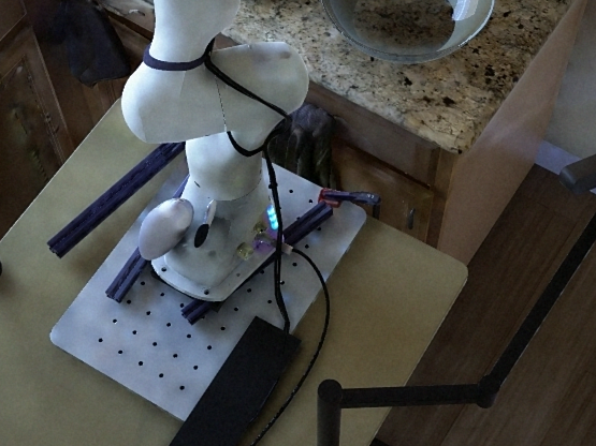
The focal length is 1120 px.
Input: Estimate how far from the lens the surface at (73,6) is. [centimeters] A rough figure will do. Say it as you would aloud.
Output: Two hundred twenty-three centimetres
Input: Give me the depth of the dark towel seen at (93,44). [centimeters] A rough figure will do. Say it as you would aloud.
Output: Two hundred thirty centimetres
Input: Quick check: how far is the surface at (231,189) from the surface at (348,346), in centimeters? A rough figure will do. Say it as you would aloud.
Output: Thirty-one centimetres
